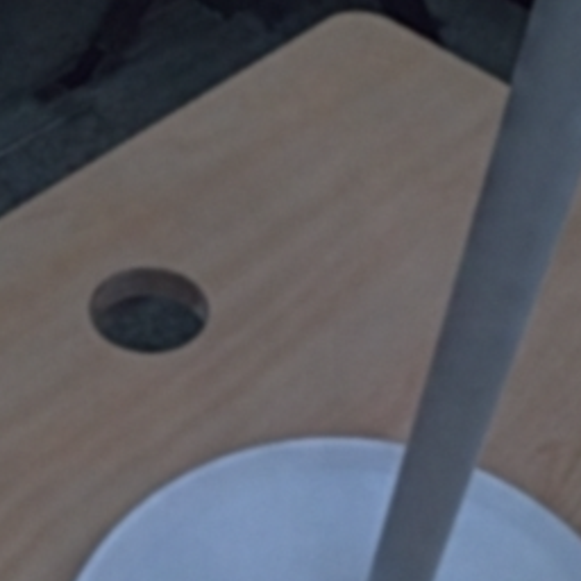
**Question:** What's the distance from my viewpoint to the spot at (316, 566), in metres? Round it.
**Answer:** 0.44

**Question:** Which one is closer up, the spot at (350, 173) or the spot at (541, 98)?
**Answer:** spot at (541, 98)

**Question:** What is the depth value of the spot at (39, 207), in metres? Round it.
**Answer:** 0.57

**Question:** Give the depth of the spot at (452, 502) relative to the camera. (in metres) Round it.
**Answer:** 0.32

